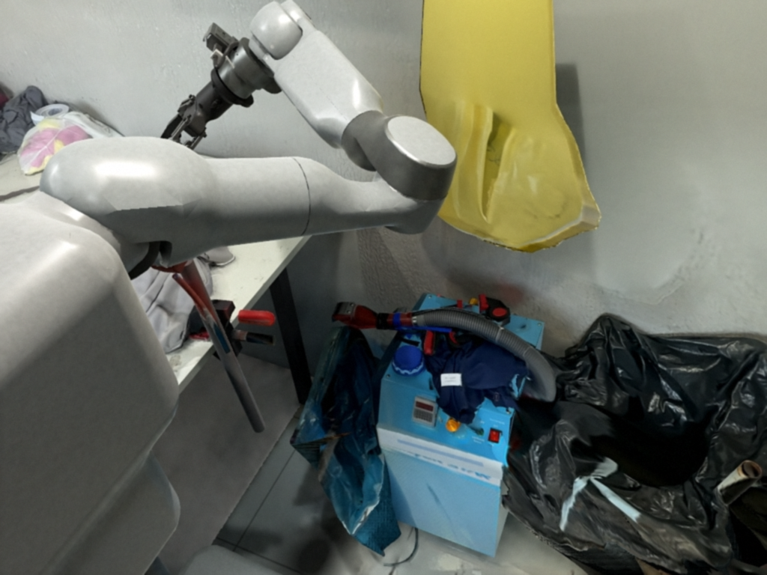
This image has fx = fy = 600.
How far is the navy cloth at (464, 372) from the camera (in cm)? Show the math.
True span ~ 18.4 cm
Edges: (433, 382), (516, 356)
Apparent span = sqrt((516 - 433)**2 + (382 - 356)**2) = 87 px
Depth = focal length * true span / apparent span = 600 * 18.4 / 87 = 126.9 cm
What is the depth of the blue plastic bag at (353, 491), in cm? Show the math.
True span ~ 15.9 cm
Edges: (329, 499), (390, 480)
Apparent span = sqrt((390 - 329)**2 + (499 - 480)**2) = 64 px
Depth = focal length * true span / apparent span = 600 * 15.9 / 64 = 149.1 cm
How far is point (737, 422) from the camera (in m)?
1.230
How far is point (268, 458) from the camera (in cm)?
185.1
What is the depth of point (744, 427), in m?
1.229
